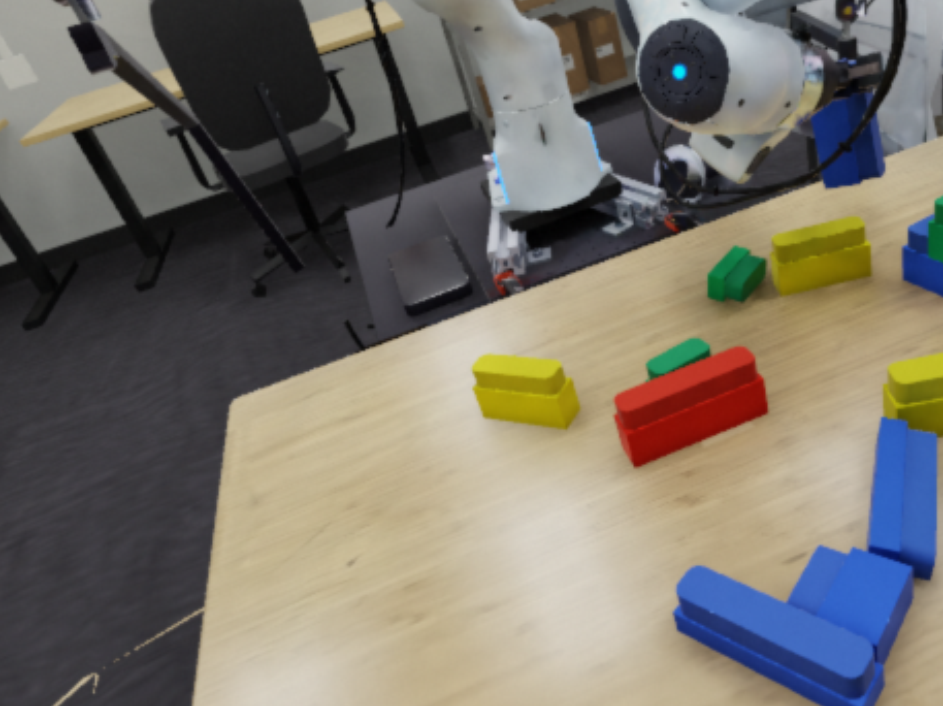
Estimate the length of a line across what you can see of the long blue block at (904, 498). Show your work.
Physical size ~ 4.4 cm
Opposite edges: (871, 498), (936, 498)
Size in pixels = 936 - 871 = 65 px
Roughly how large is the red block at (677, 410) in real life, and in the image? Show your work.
Physical size ~ 13.0 cm
Opposite edges: (619, 433), (761, 377)
Size in pixels = sqrt((761 - 619)**2 + (433 - 377)**2) = 153 px
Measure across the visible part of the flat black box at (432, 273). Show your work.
Physical size ~ 9.4 cm
Opposite edges: (398, 286), (460, 263)
Size in pixels = sqrt((460 - 398)**2 + (286 - 263)**2) = 66 px
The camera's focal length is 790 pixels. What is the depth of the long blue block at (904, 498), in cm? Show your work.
Depth = focal length * physical size / size in pixels = 790 * 4.4 / 65 = 53.5 cm
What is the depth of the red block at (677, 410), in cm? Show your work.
Depth = focal length * physical size / size in pixels = 790 * 13.0 / 153 = 67.1 cm
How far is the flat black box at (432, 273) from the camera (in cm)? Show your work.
Depth = focal length * physical size / size in pixels = 790 * 9.4 / 66 = 112.5 cm
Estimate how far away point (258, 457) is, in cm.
82.2
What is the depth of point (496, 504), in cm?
67.7
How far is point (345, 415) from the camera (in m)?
0.847
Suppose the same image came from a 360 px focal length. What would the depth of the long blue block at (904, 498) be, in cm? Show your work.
Depth = focal length * physical size / size in pixels = 360 * 4.4 / 65 = 24.4 cm
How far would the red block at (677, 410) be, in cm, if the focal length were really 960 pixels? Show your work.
Depth = focal length * physical size / size in pixels = 960 * 13.0 / 153 = 81.6 cm
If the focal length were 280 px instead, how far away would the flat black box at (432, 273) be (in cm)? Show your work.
Depth = focal length * physical size / size in pixels = 280 * 9.4 / 66 = 39.9 cm
